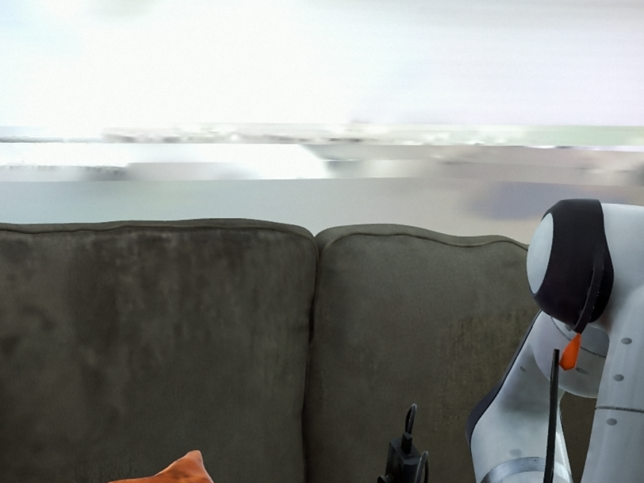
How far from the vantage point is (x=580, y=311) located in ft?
4.93

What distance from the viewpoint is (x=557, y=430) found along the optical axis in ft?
6.23

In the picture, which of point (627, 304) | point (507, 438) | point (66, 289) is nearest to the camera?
point (627, 304)

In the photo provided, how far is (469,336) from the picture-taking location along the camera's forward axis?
2.45 metres

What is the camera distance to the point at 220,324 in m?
2.33

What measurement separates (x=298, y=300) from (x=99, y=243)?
11.20 inches

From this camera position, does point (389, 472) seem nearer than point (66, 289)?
Yes

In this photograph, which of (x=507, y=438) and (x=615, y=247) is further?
(x=507, y=438)

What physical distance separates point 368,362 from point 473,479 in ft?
0.74

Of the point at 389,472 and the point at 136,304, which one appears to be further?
the point at 136,304

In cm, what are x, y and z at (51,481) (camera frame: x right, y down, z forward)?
(-32.1, 28.6, 221.8)

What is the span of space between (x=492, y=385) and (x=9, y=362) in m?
0.65

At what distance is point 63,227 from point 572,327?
90.8 cm

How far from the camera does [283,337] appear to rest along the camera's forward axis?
93.78 inches

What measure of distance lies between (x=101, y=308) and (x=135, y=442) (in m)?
0.17

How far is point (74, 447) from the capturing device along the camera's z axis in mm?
2225

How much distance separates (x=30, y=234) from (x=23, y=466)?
0.909 ft

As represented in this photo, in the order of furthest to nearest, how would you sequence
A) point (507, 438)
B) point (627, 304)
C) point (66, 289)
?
point (66, 289) → point (507, 438) → point (627, 304)

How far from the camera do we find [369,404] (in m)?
2.42

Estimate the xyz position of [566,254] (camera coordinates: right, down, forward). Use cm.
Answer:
(19.7, 1.0, 150.2)

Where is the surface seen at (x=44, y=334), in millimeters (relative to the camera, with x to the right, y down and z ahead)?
(-328, 110, 2208)

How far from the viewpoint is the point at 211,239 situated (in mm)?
2337

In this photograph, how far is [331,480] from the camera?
7.992 feet
